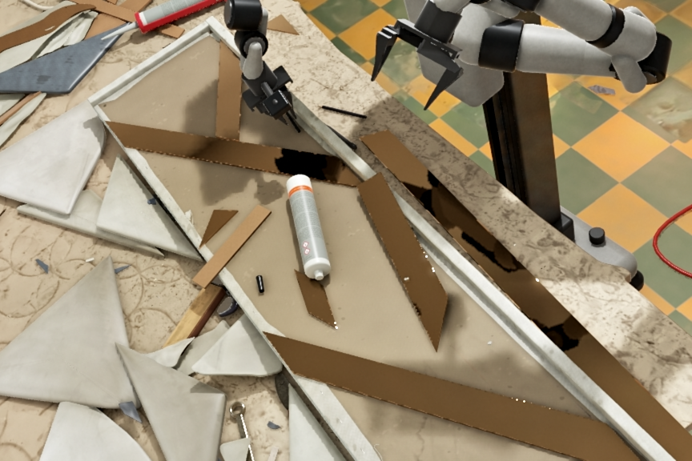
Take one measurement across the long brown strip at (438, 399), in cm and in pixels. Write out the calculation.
Actual size ≈ 58.6 cm
Opposite edges: (281, 357), (633, 452)
Size in pixels = √((633 − 281)² + (452 − 357)²) = 365 px
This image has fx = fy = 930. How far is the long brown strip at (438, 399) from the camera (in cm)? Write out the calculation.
Depth = focal length × actual size / size in pixels = 930 × 58.6 / 365 = 149.3 cm
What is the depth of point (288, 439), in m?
1.611
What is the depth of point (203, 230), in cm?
186.6
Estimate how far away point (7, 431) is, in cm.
179.8
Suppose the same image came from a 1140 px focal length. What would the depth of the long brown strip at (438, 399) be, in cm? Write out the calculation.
Depth = focal length × actual size / size in pixels = 1140 × 58.6 / 365 = 183.0 cm
